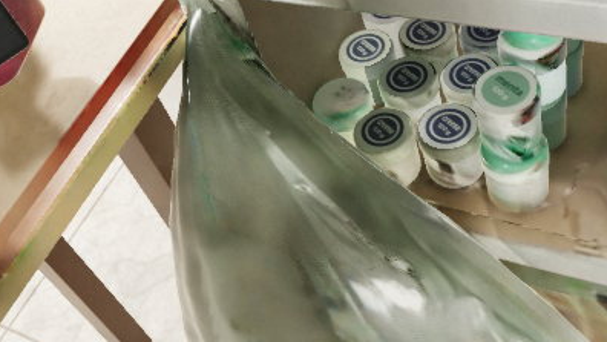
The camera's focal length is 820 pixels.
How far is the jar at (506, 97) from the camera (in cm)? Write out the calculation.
Actual size ≈ 7.9 cm
Edges: (506, 64), (506, 157)
Size in the image = 157 - 64 = 93 px
Depth = focal length × actual size / size in the image = 820 × 7.9 / 93 = 69.7 cm
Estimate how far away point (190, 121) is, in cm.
62.5
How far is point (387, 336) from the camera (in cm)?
68.1
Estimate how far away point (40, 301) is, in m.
1.668
